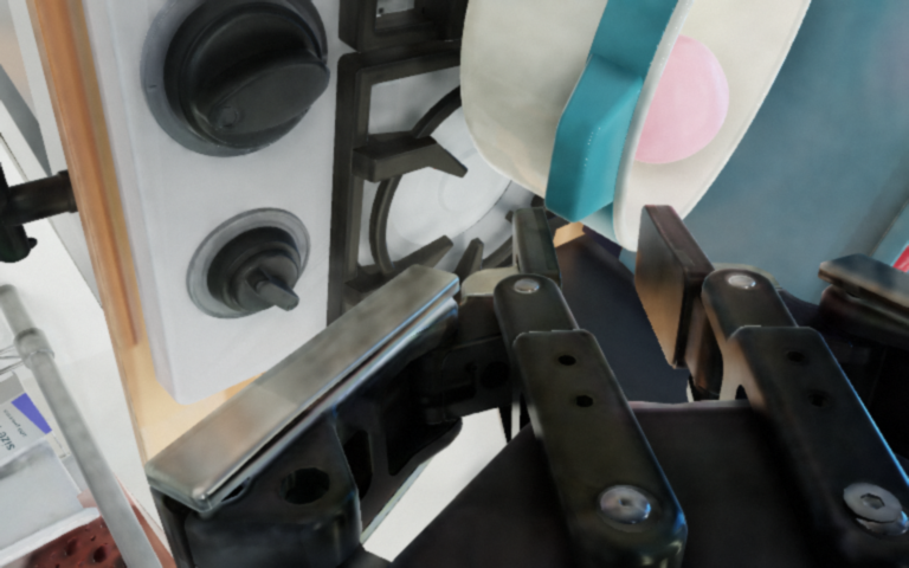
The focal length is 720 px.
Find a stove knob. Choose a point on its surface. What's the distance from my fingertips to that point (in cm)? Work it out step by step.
Where the fingertips would meet: pixel (590, 238), depth ≈ 17.0 cm
Stove knob: pixel (259, 77), depth ≈ 19.9 cm
Ahead = object depth - fingertip depth = 19.9 - 17.0 = 2.9 cm
Right of the fingertips ≈ -8.6 cm
Down from the fingertips ≈ -4.6 cm
Straight-line distance = √(ahead² + right² + down²) = √(2.9² + (-8.6)² + (-4.6)²) = 10.2 cm
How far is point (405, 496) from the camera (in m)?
2.00
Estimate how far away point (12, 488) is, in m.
0.81
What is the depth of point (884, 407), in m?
0.12
